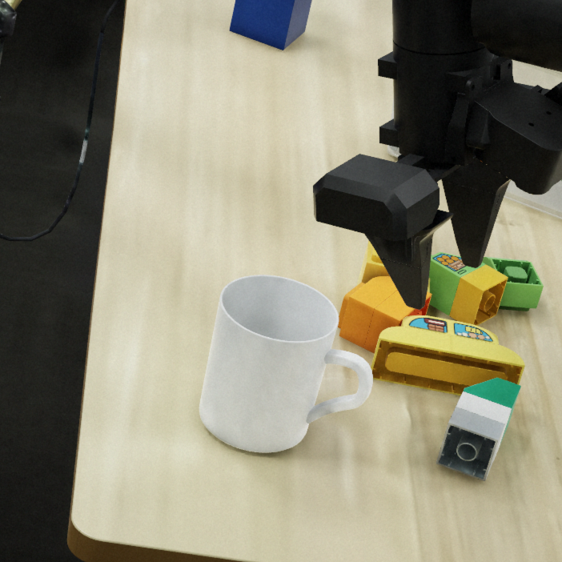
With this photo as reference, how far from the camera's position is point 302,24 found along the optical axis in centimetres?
166.6

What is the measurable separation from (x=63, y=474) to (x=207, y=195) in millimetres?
1148

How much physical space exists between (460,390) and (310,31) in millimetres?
536

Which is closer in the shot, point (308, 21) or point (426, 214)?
point (426, 214)

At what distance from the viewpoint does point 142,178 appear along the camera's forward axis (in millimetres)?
1403

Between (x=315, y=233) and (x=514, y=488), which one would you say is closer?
(x=514, y=488)

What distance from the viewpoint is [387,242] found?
1107 millimetres

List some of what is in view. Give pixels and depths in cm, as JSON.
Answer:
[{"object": "blue block", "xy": [268, 27], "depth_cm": 163.7}, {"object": "white mug", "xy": [287, 351], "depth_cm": 110.5}, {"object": "long yellow block", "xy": [417, 346], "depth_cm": 122.5}]

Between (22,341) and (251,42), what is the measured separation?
1.165 m

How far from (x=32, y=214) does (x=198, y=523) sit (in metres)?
1.992

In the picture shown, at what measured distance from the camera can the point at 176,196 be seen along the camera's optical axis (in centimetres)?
139.1

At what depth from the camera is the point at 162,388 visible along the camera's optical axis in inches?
46.63

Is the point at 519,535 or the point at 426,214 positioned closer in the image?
the point at 426,214

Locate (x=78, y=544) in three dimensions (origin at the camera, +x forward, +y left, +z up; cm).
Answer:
(106.0, 11.1, -14.5)

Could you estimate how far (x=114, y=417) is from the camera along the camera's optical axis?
3.770 feet

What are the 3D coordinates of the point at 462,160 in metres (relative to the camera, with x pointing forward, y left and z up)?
(1.074, -0.101, 0.067)

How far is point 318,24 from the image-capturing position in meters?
1.706

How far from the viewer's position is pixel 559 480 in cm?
118.7
